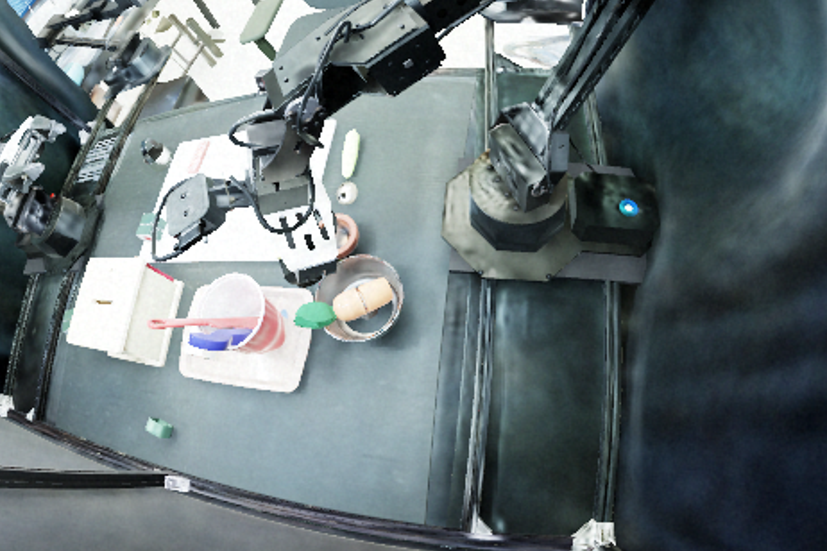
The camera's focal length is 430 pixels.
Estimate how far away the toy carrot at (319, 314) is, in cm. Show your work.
True size: about 8.8 cm
Edge pixels: (295, 322), (361, 301)
Apparent size = sqrt((361 - 295)^2 + (322 - 301)^2) = 69 px
Distance = focal length * true size / apparent size = 430 * 8.8 / 69 = 54.8 cm
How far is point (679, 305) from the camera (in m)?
0.33
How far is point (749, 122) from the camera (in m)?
0.28
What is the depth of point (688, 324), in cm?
30.0
